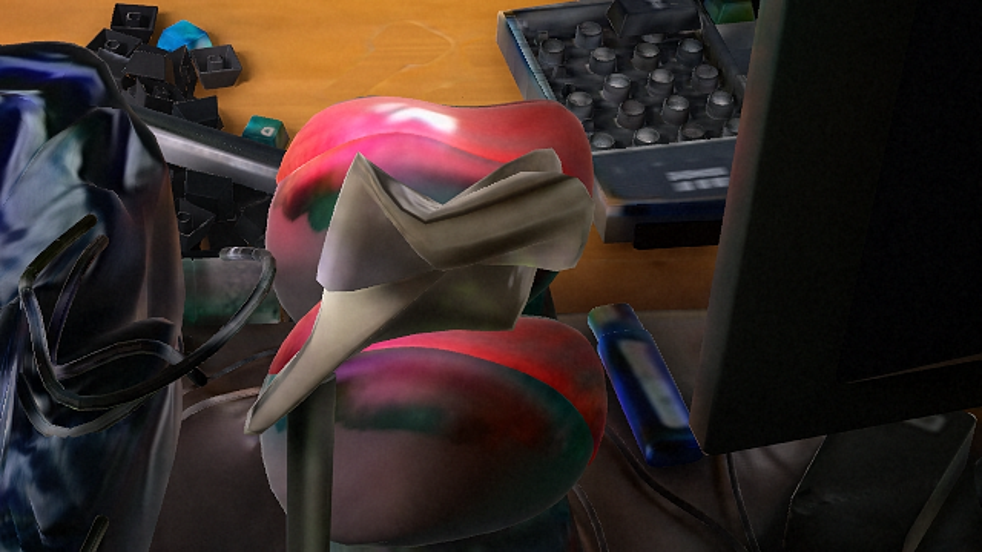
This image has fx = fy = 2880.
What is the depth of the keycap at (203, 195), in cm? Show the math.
Real size: about 1.8 cm
Edges: (186, 195), (232, 195)
Size in pixels = 232 - 186 = 46 px
Distance from the camera = focal length * real size / size in pixels = 2880 * 1.8 / 46 = 112.7 cm
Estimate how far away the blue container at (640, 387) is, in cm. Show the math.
Real size: about 2.1 cm
Edges: (618, 397), (670, 374)
Size in pixels = sqrt((670 - 618)^2 + (397 - 374)^2) = 57 px
Distance from the camera = focal length * real size / size in pixels = 2880 * 2.1 / 57 = 106.1 cm
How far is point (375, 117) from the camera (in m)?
0.879
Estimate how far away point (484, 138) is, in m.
0.879
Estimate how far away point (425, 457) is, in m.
0.789
